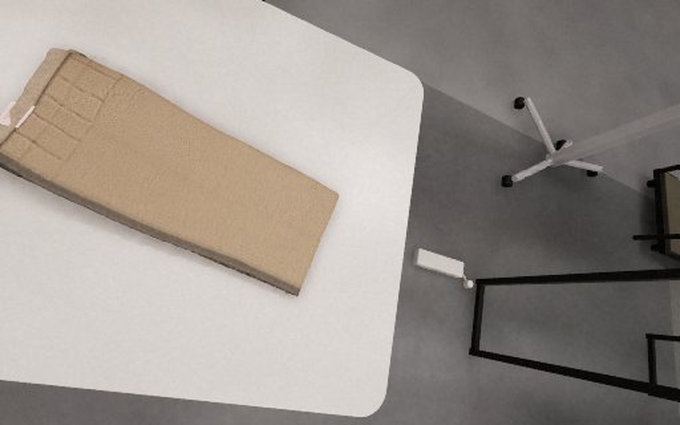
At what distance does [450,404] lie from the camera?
4.782 ft

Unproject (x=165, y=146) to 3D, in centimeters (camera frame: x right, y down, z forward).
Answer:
(-22.3, -8.4, 45.2)

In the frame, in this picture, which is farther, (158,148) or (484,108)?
(484,108)

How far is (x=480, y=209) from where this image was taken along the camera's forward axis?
5.710 ft

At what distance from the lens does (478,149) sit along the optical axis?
5.974ft

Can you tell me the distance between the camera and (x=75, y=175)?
1.331 feet

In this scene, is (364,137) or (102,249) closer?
(102,249)

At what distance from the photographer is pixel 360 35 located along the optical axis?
167.3 cm

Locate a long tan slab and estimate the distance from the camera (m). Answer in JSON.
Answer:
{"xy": [211, 199], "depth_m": 0.470}

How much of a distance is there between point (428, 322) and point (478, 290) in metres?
0.30

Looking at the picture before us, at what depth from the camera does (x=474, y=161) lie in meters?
1.79

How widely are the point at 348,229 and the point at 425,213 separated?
43.88 inches

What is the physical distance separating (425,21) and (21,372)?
2049mm

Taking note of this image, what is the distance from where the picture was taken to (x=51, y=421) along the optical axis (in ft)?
3.18

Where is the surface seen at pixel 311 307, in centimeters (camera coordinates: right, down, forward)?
(-4.1, 13.6, 50.7)

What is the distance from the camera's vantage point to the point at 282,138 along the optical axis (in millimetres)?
548

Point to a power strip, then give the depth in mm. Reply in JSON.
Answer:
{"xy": [420, 258], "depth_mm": 1498}

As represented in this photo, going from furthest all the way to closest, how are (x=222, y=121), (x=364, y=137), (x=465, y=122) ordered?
(x=465, y=122) > (x=364, y=137) > (x=222, y=121)

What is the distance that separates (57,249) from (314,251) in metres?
0.31
